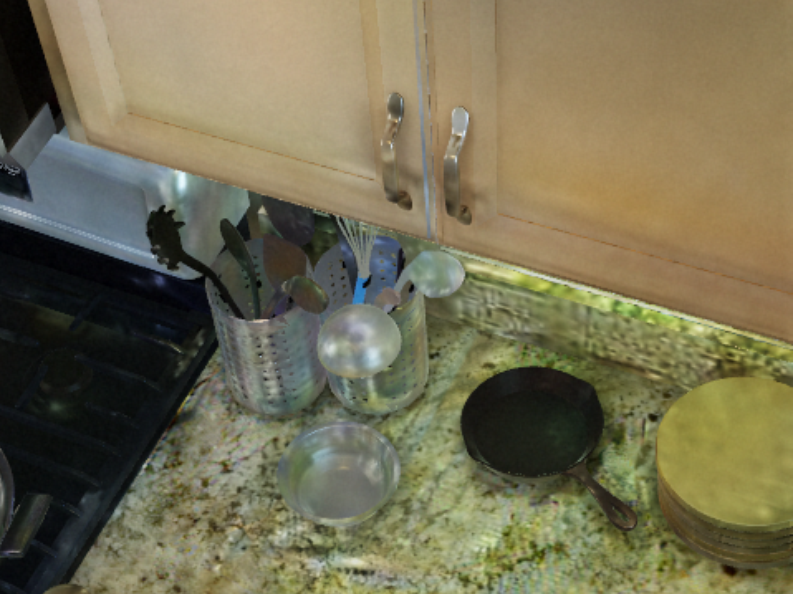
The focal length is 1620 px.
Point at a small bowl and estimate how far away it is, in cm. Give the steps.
Location: (312, 470)
Opposite edges: (276, 474), (400, 474)
Size in pixels = 400 − 276 = 124 px
True size ≈ 13.8 cm
Depth = focal length × true size ÷ size in pixels = 1620 × 13.8 ÷ 124 = 180.3 cm
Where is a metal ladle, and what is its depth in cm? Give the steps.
Location: (373, 340)
Opposite edges: (318, 340), (400, 340)
Size in pixels = 400 − 318 = 82 px
True size ≈ 8.5 cm
Depth = focal length × true size ÷ size in pixels = 1620 × 8.5 ÷ 82 = 167.9 cm
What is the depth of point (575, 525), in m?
1.78
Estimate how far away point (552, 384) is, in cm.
186.4
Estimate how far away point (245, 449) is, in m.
1.89
